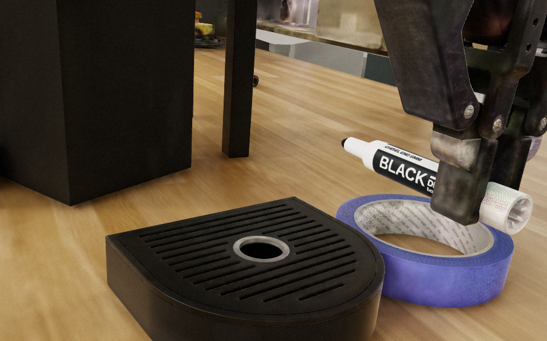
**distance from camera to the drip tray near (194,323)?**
It's roughly 205 millimeters from the lens.

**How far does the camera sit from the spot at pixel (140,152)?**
394 millimeters from the camera.

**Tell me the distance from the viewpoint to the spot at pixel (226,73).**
474 millimeters.

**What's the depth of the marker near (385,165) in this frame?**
Roughly 269 millimeters from the viewpoint.

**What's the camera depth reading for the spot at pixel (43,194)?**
I'd estimate 366 millimeters.

